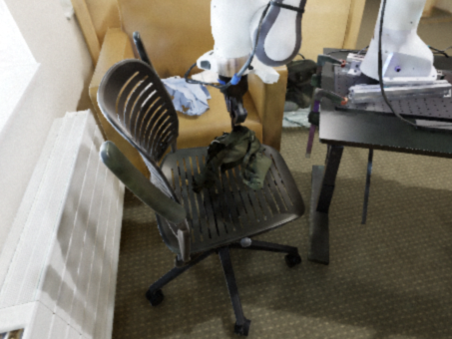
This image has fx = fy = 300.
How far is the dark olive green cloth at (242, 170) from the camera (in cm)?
97.3
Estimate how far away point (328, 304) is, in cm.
123.6
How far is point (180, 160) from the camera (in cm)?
117.9
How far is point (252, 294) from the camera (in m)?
1.268
